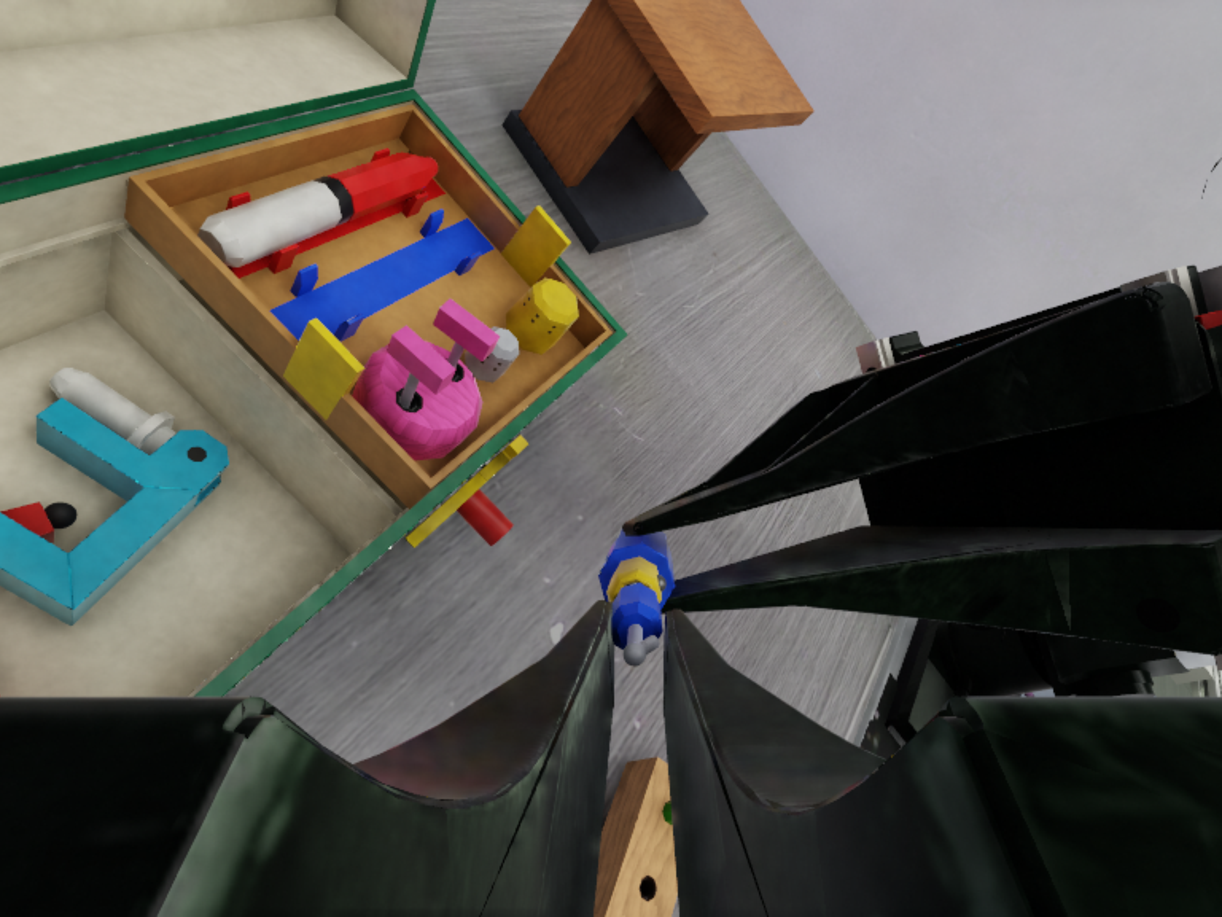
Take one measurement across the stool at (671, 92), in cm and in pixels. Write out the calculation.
Real size ≈ 19.2 cm
Edges: (541, 182), (761, 32)
Apparent size = sqrt((761 - 541)^2 + (182 - 32)^2) = 266 px
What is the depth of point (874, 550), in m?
0.171
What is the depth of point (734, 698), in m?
0.077
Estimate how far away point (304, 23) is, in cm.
29.6
